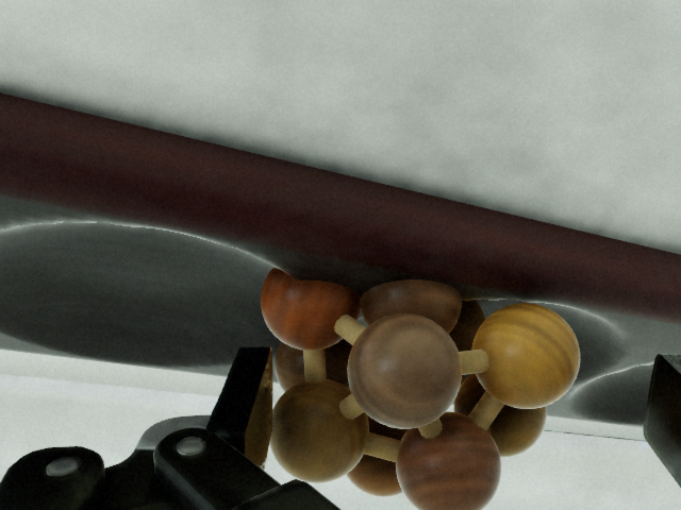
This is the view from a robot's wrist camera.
### Measured from the camera, is the surface at x=221, y=81 farther than the surface at x=571, y=294?
Options: No | Yes
No

### Between the surface at x=570, y=23 and the surface at x=661, y=234, what's closest to the camera?
Options: the surface at x=570, y=23 | the surface at x=661, y=234
the surface at x=570, y=23

### Need depth of the surface at x=267, y=179 from the camera.
Options: 24.8 cm | 82.7 cm | 45.3 cm | 13.6 cm
13.6 cm

### I'm checking: the surface at x=445, y=96 further than 30 cm from the camera?
Options: No | Yes
No

### From the viewpoint of this shot, is the surface at x=648, y=334 under 8 cm away?
Options: No | Yes
No

